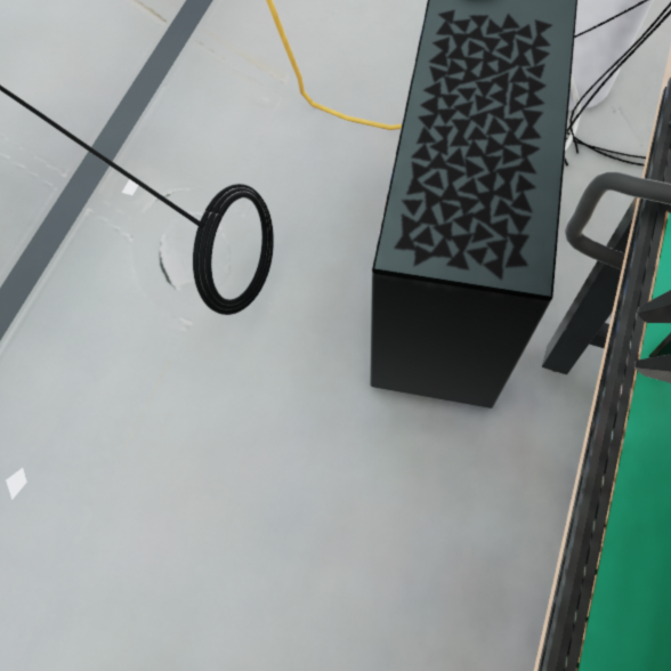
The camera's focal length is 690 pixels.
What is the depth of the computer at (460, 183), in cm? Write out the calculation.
Physical size ≈ 23.7 cm
Edge pixels: (392, 171), (561, 201)
Apparent size = sqrt((561 - 392)^2 + (201 - 171)^2) = 172 px
Distance = focal length * physical size / apparent size = 690 * 23.7 / 172 = 95.1 cm
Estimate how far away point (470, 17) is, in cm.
110.6
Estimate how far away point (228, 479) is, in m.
1.296
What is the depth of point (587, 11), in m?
1.392
